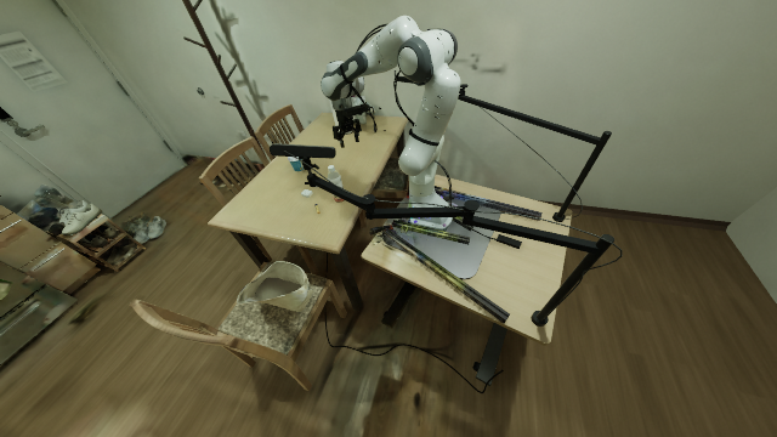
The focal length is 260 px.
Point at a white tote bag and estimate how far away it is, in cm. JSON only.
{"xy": [281, 283], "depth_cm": 142.7}
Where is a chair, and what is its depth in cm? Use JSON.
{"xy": [290, 329], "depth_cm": 124.8}
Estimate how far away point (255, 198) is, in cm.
145.1
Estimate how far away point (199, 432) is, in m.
1.35
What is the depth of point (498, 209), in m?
1.25
